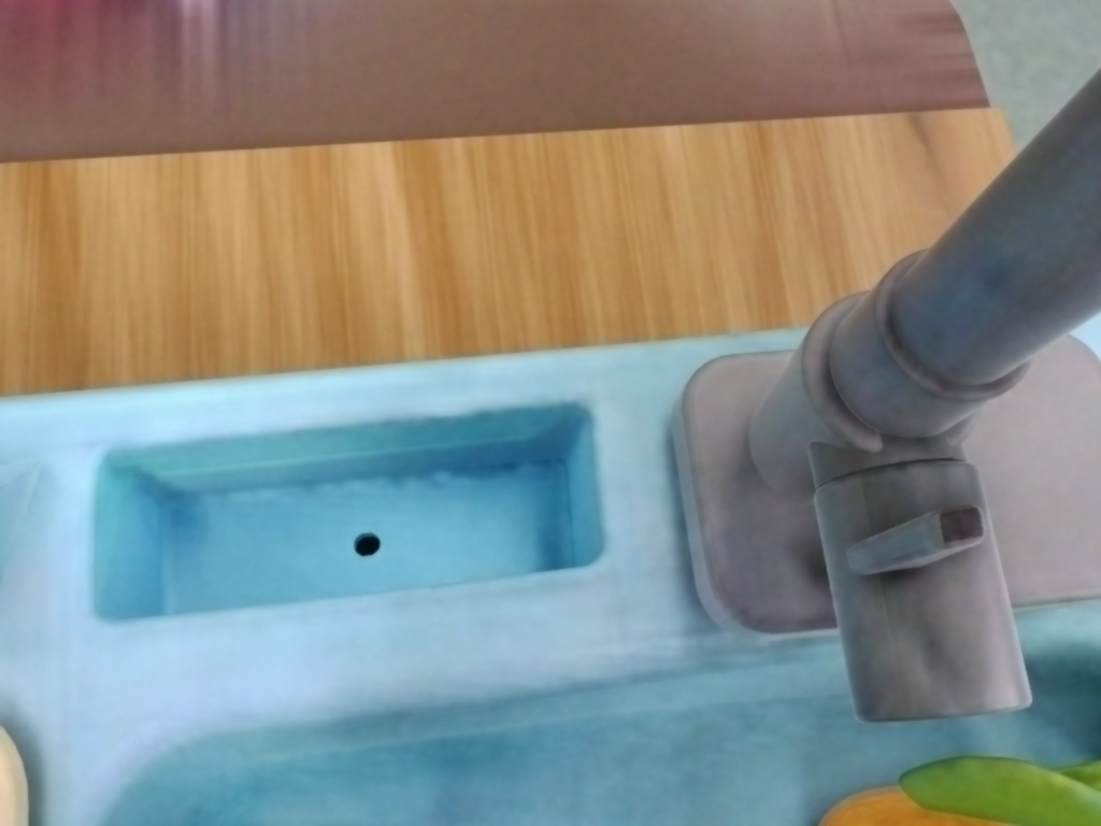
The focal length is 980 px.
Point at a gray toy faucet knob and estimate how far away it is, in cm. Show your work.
Location: (942, 586)
Endpoints: (898, 465), (945, 718)
Apparent span = sqrt((945 - 898)**2 + (718 - 465)**2) = 257 px
True span ~ 3.5 cm
Depth = focal length * true span / apparent span = 980 * 3.5 / 257 = 13.3 cm
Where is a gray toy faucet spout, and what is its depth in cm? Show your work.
Location: (1005, 268)
Endpoints: (956, 219), (1066, 334)
Apparent span = sqrt((1066 - 956)**2 + (334 - 219)**2) = 159 px
True span ~ 1.7 cm
Depth = focal length * true span / apparent span = 980 * 1.7 / 159 = 10.5 cm
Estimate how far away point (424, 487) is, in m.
0.226
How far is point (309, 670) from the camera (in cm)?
17.6
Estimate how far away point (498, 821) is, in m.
0.221
